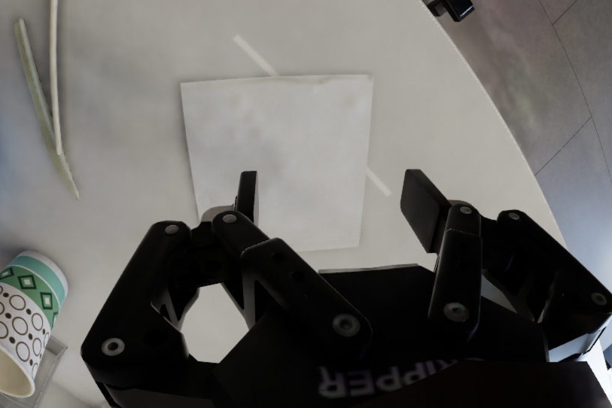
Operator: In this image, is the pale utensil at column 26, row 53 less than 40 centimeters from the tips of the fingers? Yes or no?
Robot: Yes.
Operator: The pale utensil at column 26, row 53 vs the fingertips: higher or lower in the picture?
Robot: The pale utensil at column 26, row 53 is higher in the picture.
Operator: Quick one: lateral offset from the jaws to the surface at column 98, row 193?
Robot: Something like 16.2 centimeters left.
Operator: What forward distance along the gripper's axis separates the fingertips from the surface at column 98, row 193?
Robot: The surface at column 98, row 193: 8.2 centimeters.
